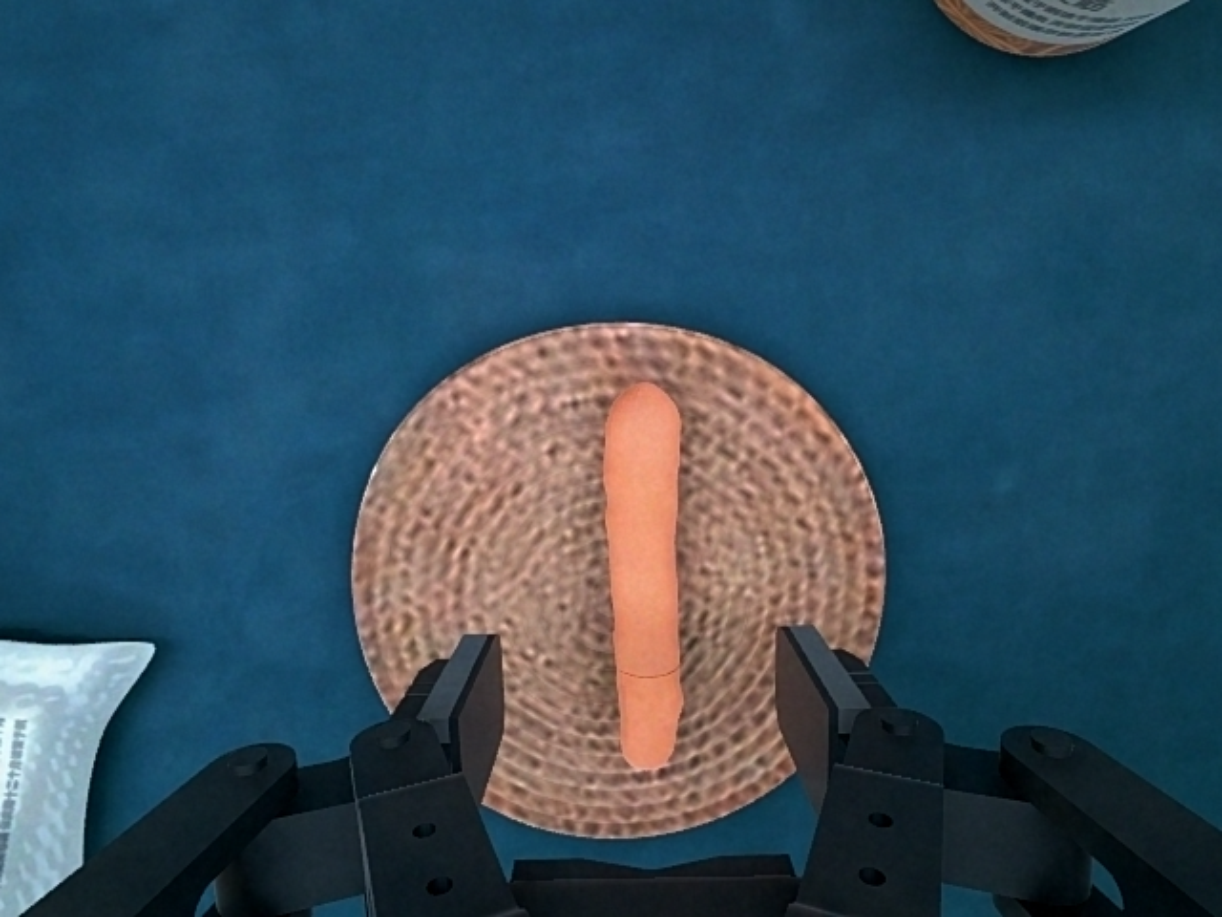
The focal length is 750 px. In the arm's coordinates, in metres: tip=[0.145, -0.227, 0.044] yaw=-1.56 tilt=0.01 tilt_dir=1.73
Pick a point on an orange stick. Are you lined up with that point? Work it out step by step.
Orange stick: at (650, 532)
Going straight down, the gripper lands at: (636, 586)
Offset right in the picture ≈ 0.004 m
Offset up in the picture ≈ 0.016 m
Picture right, in the arm's axes = (cos(yaw), sin(yaw)) = (cos(-1.56), sin(-1.56)) = (0.011, -1.000)
Picture up, in the arm's axes = (-sin(yaw), cos(yaw)) = (1.000, 0.011)
Move = offset right × picture right + offset up × picture up = 0.004 × (0.011, -1.000) + 0.016 × (1.000, 0.011) = (0.016, -0.004) m
New position = tip + move = (0.145, -0.227) + (0.016, -0.004) = (0.161, -0.231) m
Length of the move = √(0.016² + (-0.004)²) = 0.016 m
Lined up (within 0.02 m)? 0.016 < 0.02, so yes
